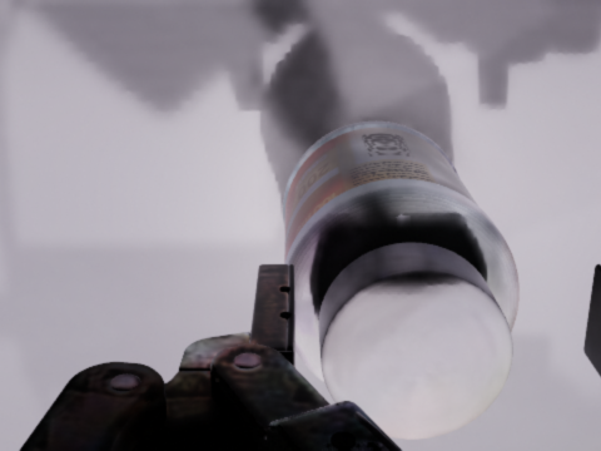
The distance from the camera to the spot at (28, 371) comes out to 27 centimetres.
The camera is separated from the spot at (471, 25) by 24 centimetres.
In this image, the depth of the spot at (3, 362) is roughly 27 centimetres.
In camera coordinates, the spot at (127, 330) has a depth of 27 centimetres.
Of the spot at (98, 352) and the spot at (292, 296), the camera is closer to the spot at (292, 296).
